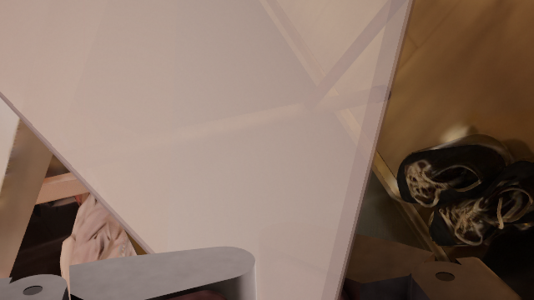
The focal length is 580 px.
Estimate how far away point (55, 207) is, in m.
1.312
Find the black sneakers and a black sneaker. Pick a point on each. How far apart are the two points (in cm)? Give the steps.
Black sneakers: at (486, 217), depth: about 82.1 cm
Black sneaker: at (436, 167), depth: about 88.6 cm
Difference in the image plane: about 8.8 cm
Depth difference = 88.6 - 82.1 = 6.5 cm
Total distance = sqrt(difference in the image plane^2 + depth difference^2) = sqrt(8.8^2 + 6.5^2) = 10.9 cm
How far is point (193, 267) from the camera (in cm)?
16.5
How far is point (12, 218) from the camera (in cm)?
46.1
